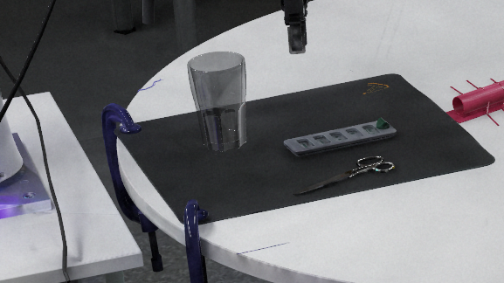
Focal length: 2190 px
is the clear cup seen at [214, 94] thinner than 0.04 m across nope
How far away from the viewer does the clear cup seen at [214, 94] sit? 2.92 m
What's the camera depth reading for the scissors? 2.87 m
